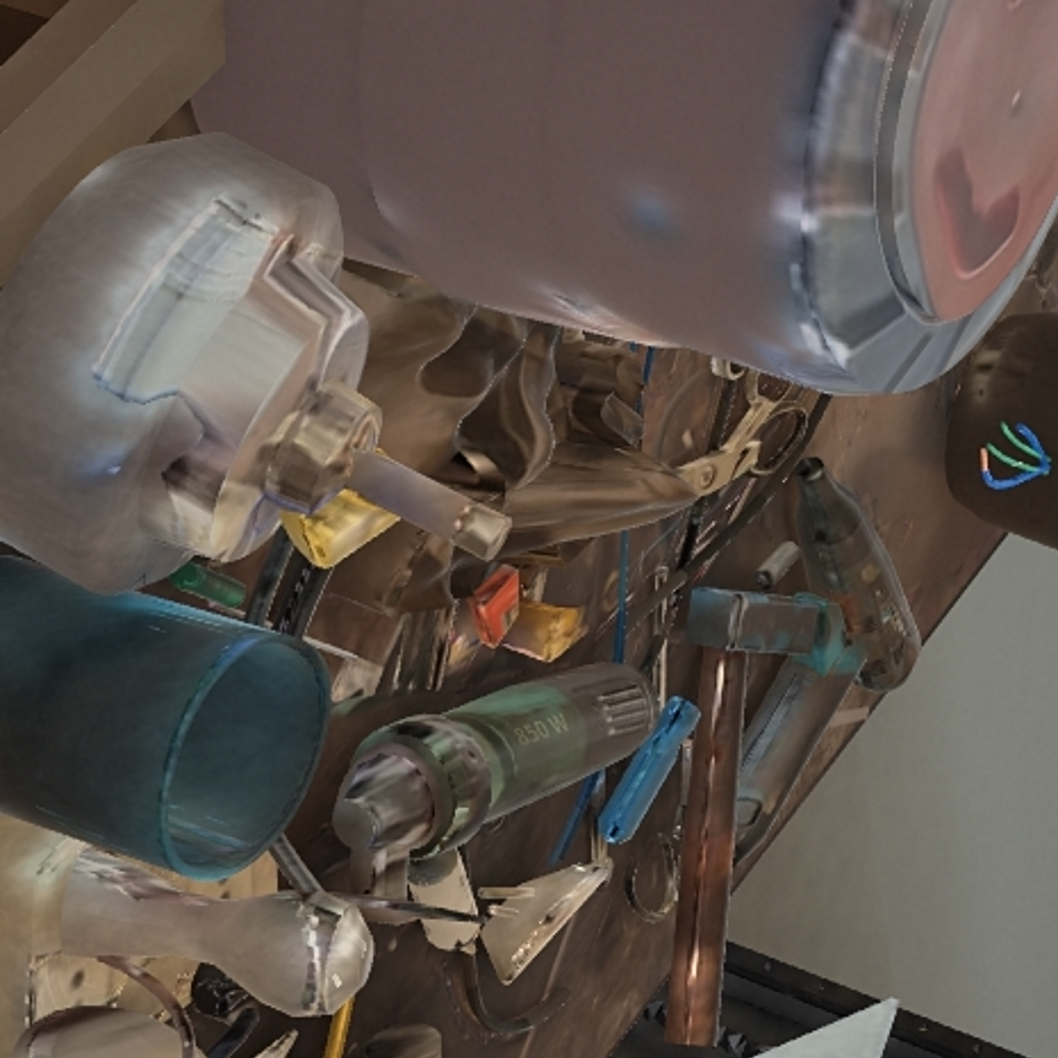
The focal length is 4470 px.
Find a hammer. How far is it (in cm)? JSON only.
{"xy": [701, 940], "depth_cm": 238.8}
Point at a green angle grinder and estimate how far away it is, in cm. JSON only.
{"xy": [597, 715], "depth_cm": 222.5}
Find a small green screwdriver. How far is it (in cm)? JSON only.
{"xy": [194, 583], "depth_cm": 194.9}
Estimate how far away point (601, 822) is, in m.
2.354
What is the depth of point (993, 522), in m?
2.622
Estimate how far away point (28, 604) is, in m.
1.793
